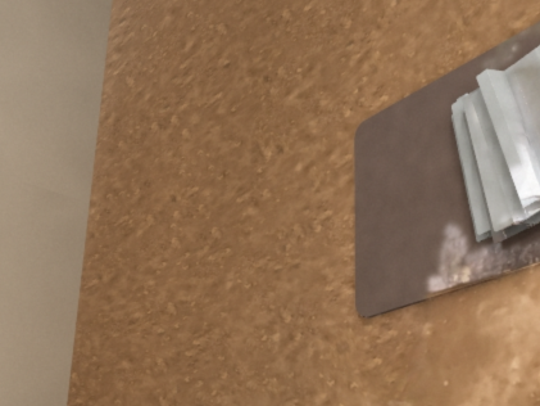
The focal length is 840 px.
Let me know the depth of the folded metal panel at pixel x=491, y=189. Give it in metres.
1.61
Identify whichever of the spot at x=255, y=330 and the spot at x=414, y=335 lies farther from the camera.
spot at x=255, y=330
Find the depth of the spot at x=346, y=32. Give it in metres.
2.26
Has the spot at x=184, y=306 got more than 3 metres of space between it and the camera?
nope
